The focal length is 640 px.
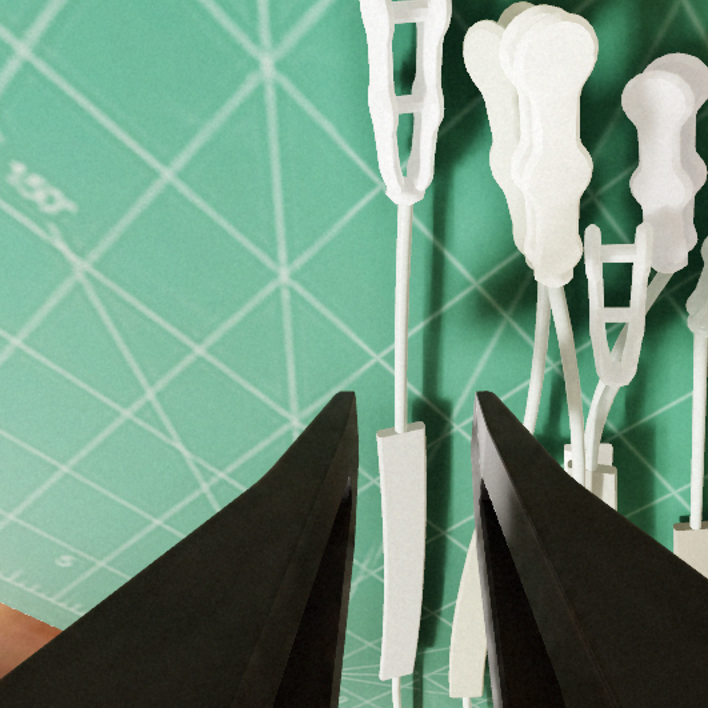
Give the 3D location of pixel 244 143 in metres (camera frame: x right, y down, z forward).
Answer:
(-0.017, -0.034, 0.105)

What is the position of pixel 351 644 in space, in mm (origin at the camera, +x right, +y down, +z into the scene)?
(0, 88, 193)

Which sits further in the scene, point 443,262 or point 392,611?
point 392,611

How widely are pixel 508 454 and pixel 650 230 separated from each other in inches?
1.69

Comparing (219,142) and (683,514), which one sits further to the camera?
(683,514)

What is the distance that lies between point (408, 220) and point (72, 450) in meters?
0.096

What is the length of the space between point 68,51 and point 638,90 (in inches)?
3.27

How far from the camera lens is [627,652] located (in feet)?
0.149

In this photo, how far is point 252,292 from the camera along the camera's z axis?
122 millimetres

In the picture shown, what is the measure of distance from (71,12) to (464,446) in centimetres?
10.6

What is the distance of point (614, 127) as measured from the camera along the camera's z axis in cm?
9.8

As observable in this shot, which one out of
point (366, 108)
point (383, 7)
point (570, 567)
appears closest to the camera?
point (570, 567)

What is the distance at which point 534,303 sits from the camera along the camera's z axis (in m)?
0.119

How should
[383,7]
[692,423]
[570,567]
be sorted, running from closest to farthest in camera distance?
1. [570,567]
2. [383,7]
3. [692,423]

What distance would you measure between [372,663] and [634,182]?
165mm

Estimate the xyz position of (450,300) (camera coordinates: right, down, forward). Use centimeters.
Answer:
(1.8, -1.0, 12.0)

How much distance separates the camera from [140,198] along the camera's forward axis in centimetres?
11.2

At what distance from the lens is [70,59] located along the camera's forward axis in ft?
0.328

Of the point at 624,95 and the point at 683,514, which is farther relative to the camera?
the point at 683,514

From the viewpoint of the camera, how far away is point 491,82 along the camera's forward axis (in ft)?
0.288

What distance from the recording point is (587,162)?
83 millimetres

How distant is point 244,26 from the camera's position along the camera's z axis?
0.095 metres

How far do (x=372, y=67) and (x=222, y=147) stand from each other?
3.0 cm
